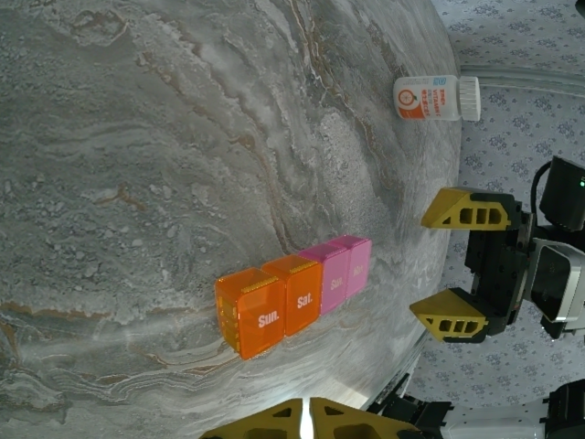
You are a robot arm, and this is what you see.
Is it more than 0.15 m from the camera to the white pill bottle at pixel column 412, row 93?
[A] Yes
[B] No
A

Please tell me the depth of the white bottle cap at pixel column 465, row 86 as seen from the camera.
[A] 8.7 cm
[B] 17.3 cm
B

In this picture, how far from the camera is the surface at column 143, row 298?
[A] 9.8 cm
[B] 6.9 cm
A

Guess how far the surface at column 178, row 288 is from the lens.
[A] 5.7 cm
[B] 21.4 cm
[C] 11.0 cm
C

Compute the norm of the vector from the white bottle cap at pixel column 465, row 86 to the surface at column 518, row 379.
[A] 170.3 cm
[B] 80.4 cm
B

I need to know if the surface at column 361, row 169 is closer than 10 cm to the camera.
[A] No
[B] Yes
A

